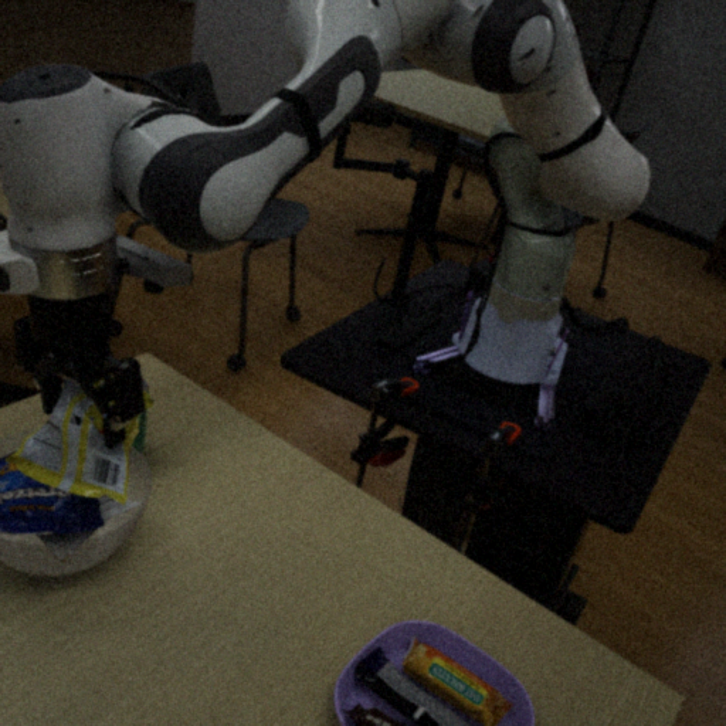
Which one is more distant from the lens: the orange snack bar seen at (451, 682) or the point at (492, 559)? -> the point at (492, 559)
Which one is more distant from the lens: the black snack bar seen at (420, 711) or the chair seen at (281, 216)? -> the chair
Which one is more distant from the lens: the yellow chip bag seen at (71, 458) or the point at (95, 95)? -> the yellow chip bag seen at (71, 458)
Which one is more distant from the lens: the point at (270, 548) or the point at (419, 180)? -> the point at (419, 180)
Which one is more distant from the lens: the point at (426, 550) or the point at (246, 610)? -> the point at (426, 550)
